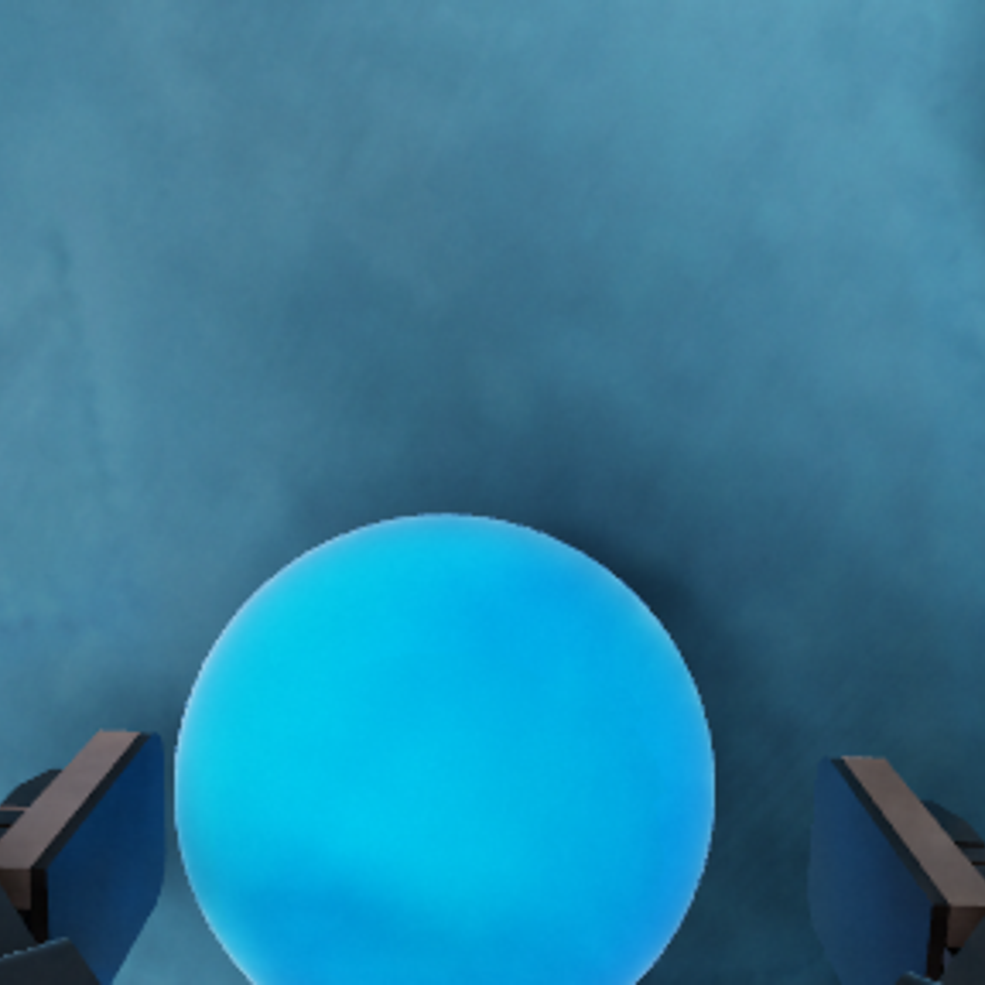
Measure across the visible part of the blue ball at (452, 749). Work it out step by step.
True size ≈ 5.8 cm
Opposite edges: (178, 749), (711, 749)
Size in the image = 711 − 178 = 533 px
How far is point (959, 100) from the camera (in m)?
0.156
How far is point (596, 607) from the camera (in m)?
0.127
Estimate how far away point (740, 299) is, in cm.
16.2
